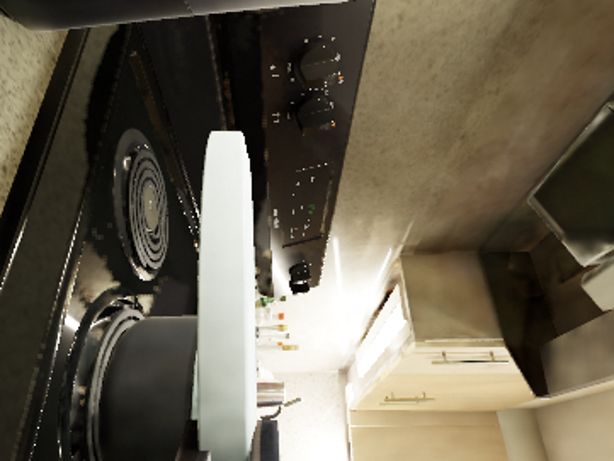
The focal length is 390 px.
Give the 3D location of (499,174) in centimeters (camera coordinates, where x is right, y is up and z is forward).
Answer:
(41.4, 10.8, 94.8)

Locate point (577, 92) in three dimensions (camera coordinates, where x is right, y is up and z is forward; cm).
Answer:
(46.1, 22.5, 78.6)

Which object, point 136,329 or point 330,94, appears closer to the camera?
point 136,329

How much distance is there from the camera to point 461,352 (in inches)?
43.63

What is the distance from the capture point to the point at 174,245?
62.6 centimetres

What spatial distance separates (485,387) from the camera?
1.518 metres

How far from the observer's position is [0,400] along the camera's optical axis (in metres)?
0.214

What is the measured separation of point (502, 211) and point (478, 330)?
32.0cm

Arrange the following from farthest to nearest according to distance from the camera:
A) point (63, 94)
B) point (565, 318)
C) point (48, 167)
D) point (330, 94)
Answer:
point (565, 318), point (330, 94), point (63, 94), point (48, 167)

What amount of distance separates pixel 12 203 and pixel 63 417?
0.183m

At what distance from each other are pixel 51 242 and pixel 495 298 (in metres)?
1.143

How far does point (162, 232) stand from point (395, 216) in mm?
680

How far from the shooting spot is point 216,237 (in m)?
0.098

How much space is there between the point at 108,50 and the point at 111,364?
0.326 metres

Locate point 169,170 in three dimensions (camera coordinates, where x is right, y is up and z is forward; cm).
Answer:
(-22.5, 8.8, 61.8)

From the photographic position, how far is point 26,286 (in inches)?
10.24

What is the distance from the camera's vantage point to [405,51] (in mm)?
689

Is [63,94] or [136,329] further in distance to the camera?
[63,94]

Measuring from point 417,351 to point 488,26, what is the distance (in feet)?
2.495

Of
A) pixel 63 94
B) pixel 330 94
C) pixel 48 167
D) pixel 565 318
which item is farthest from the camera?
pixel 565 318

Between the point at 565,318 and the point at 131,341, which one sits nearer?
the point at 131,341

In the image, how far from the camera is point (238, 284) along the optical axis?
0.093m

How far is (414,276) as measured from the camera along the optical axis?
117.7cm
